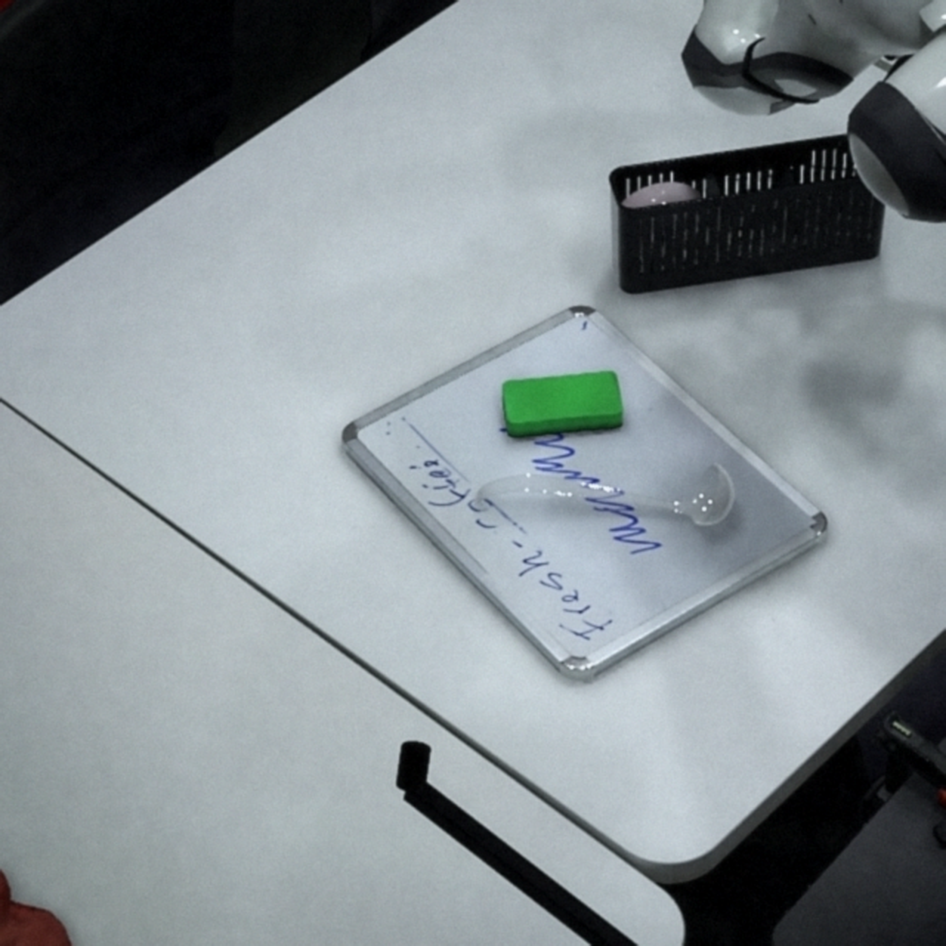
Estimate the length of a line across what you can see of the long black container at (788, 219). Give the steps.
Physical size ~ 12.4 cm
Opposite edges: (736, 149), (755, 276)
Size in the image = sqrt((755 - 736)**2 + (276 - 149)**2) = 128 px
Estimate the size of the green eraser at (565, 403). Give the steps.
Physical size ~ 10.5 cm
Opposite edges: (504, 409), (620, 399)
Size in the image = sqrt((620 - 504)**2 + (409 - 399)**2) = 116 px
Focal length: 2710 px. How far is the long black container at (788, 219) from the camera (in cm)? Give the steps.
Depth = focal length * physical size / size in the image = 2710 * 12.4 / 128 = 262.5 cm
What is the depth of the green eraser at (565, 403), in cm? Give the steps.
Depth = focal length * physical size / size in the image = 2710 * 10.5 / 116 = 245.3 cm
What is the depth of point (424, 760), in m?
1.579
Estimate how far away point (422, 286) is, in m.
2.587
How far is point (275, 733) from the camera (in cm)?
222.3
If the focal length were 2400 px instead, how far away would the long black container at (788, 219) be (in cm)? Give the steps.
Depth = focal length * physical size / size in the image = 2400 * 12.4 / 128 = 232.5 cm
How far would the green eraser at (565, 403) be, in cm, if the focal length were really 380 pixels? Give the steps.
Depth = focal length * physical size / size in the image = 380 * 10.5 / 116 = 34.4 cm
